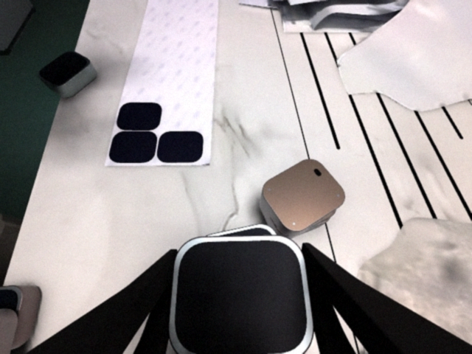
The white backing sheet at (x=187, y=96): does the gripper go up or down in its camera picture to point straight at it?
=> up
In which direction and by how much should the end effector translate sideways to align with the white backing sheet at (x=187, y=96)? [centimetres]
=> 6.3 centimetres left
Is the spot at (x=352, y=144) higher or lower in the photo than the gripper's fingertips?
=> higher
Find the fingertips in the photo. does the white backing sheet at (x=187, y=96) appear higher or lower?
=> higher
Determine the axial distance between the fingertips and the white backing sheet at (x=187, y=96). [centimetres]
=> 23.2 centimetres
